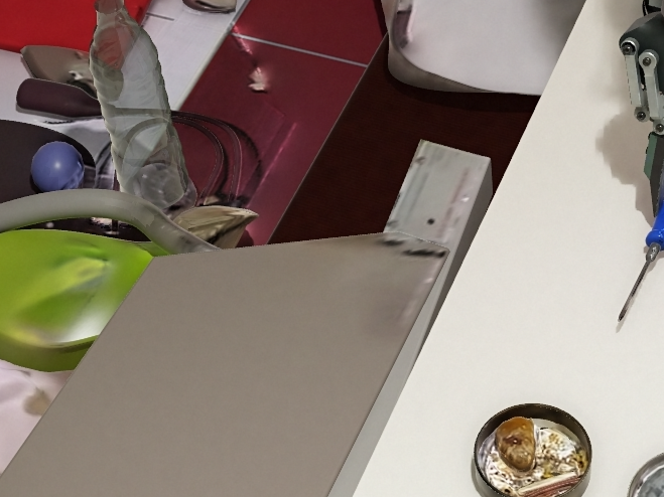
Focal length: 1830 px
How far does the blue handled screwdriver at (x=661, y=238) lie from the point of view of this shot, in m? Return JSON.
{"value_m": 1.11}

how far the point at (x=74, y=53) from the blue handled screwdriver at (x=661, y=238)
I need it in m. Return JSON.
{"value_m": 0.79}

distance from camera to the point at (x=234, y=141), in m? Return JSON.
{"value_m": 1.66}

